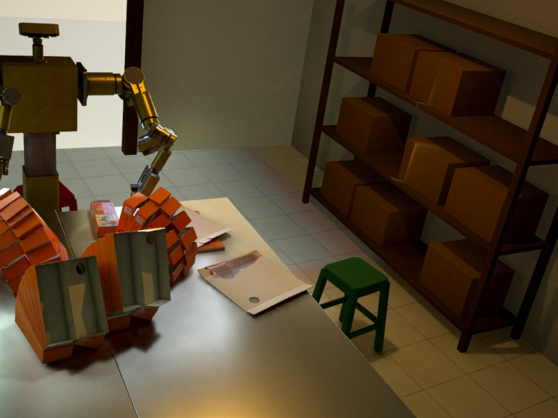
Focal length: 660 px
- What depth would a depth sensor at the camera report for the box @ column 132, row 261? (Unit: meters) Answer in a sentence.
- I'd estimate 2.15 metres.
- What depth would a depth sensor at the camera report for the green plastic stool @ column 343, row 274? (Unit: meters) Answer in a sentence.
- I'd estimate 3.24 metres.
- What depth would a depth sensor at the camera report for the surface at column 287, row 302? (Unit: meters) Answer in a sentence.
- I'd estimate 2.48 metres.
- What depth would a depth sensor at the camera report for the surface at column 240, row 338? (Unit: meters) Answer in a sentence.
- I'd estimate 2.25 metres.
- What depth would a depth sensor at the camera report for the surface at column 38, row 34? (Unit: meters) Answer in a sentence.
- I'd estimate 2.67 metres.
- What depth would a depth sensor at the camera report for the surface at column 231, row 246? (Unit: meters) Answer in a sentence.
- I'd estimate 2.79 metres.
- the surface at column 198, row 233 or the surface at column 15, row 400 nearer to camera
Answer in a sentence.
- The surface at column 15, row 400 is in front.
